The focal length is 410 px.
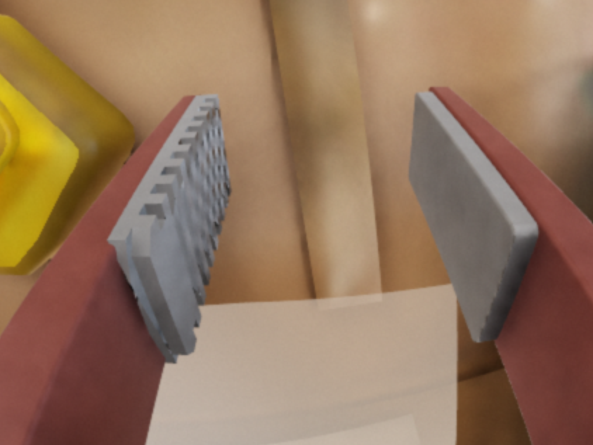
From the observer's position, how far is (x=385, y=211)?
10.7 centimetres

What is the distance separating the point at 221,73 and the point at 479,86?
0.216 feet

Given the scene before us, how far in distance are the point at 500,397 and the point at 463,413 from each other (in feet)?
0.05

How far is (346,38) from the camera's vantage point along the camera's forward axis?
0.290 feet

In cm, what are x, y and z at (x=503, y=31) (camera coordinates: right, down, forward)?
(5.4, -4.8, 8.9)

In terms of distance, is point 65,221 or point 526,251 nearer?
point 526,251

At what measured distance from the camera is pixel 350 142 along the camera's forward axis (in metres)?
0.10

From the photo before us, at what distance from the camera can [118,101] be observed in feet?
0.32

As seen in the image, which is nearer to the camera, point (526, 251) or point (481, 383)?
point (526, 251)

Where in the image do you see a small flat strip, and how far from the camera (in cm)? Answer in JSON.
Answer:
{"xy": [340, 121], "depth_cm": 9.5}

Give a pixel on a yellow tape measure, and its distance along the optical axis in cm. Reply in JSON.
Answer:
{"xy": [0, 153], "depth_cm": 7.5}

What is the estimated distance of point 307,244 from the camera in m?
0.11

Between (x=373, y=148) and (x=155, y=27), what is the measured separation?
0.06 m

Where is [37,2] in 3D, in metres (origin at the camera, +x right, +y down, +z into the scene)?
(-0.073, -0.059, 0.087)

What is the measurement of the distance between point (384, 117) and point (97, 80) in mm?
75

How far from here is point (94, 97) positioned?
3.60 inches

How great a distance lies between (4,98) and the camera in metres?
0.07

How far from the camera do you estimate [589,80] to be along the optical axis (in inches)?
3.62

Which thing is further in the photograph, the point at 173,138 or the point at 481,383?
the point at 481,383
